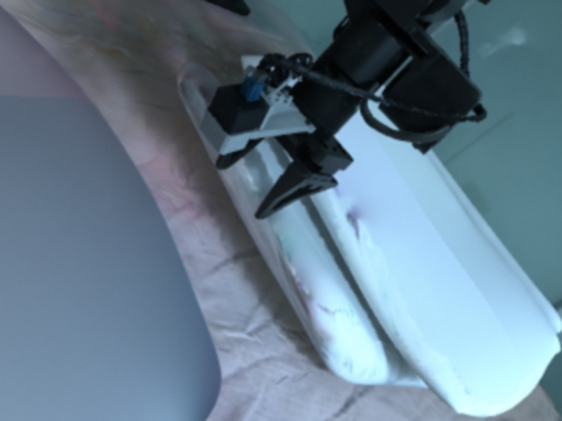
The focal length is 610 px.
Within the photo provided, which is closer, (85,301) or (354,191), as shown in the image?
(85,301)

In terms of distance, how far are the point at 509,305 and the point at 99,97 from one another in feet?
1.663

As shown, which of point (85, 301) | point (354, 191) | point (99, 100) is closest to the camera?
point (85, 301)

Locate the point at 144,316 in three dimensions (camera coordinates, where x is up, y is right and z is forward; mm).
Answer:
(-72, -91, 422)

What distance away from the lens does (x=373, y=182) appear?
71.2 centimetres

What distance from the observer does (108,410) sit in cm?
35.4

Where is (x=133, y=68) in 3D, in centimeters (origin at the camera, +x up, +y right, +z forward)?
(16.3, -16.7, 73.3)

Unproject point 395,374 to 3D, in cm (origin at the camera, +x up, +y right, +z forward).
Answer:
(-18.1, 12.6, 65.6)

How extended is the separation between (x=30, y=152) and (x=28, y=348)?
5.99 inches

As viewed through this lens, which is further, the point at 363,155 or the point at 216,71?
the point at 216,71

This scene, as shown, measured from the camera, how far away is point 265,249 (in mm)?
605

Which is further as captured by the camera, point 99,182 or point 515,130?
point 515,130

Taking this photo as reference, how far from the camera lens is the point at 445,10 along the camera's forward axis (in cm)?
48.2

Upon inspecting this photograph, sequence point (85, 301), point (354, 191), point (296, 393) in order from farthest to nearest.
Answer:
point (354, 191) → point (296, 393) → point (85, 301)

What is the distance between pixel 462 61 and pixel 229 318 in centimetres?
31.4

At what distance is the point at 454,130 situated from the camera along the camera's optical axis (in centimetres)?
151.3

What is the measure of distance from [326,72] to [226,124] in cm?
10.6

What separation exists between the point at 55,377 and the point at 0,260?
0.232ft

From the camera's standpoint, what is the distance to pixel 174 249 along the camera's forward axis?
0.510m

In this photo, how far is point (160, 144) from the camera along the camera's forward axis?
2.226 feet

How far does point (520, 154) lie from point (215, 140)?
113.8 centimetres

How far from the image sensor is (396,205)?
0.708 metres

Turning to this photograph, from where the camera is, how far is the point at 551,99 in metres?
1.395
